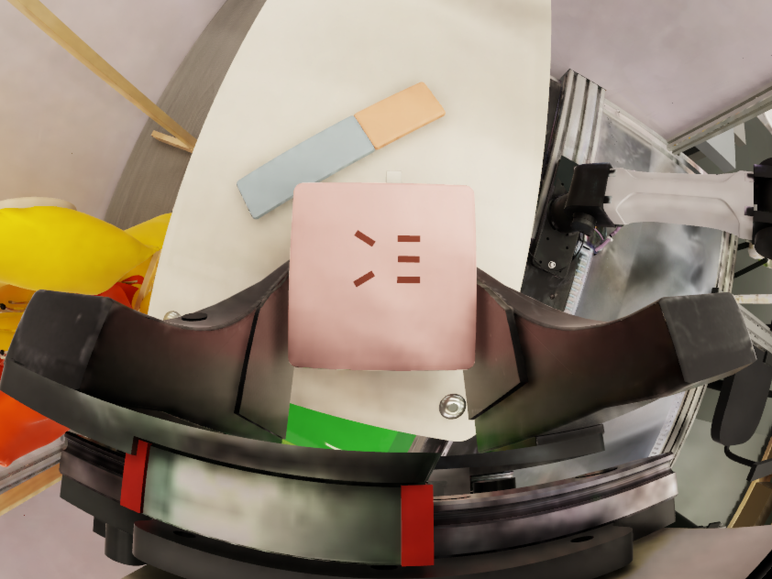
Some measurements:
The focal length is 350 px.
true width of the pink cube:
6 cm
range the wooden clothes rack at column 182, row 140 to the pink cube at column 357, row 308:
48 cm
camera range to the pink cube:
10 cm
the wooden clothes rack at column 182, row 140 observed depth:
45 cm
